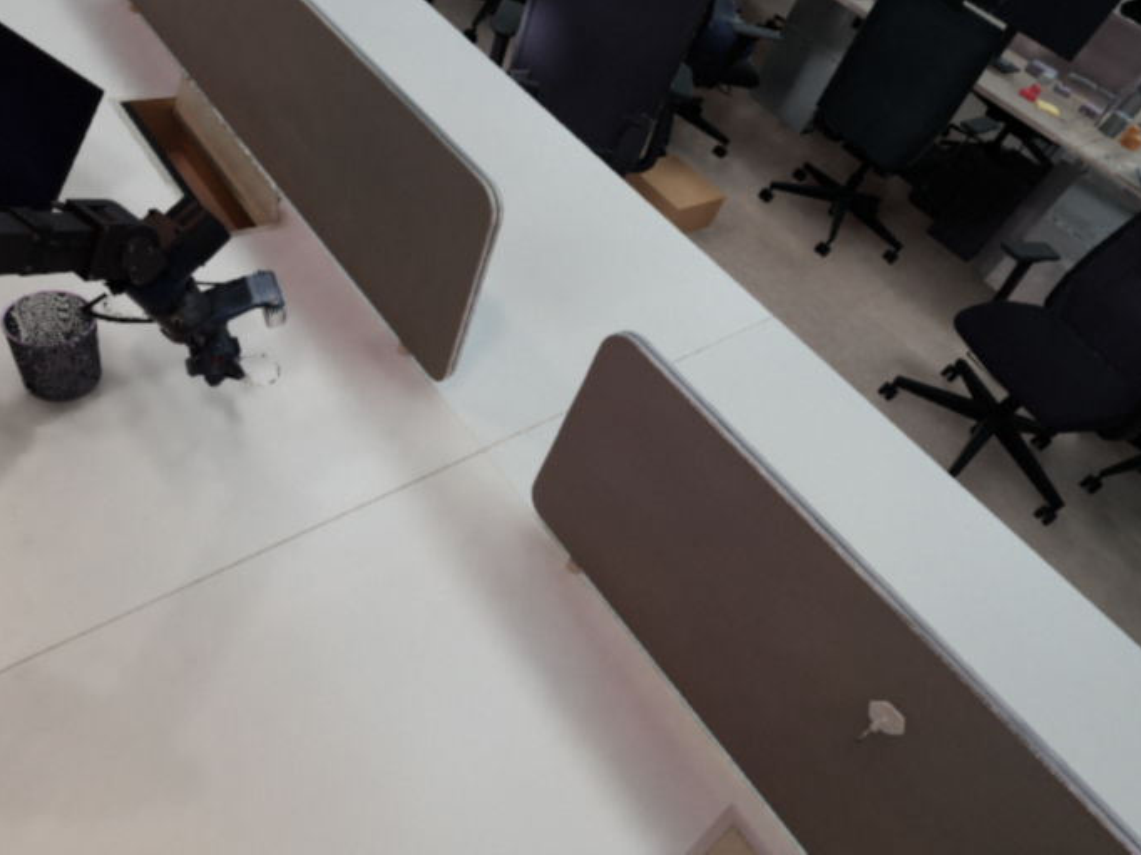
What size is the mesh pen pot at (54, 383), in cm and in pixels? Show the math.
Actual size ≈ 12.8 cm
Edge pixels: (35, 291), (78, 398)
Size in the image = √((78 − 35)² + (398 − 291)²) = 115 px
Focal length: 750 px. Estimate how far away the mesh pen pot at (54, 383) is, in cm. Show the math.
Depth = focal length × actual size / size in the image = 750 × 12.8 / 115 = 83.5 cm
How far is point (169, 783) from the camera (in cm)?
66.3
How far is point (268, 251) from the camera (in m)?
1.148
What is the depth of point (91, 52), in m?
1.352
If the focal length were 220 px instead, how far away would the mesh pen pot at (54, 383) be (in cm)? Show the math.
Depth = focal length × actual size / size in the image = 220 × 12.8 / 115 = 24.5 cm
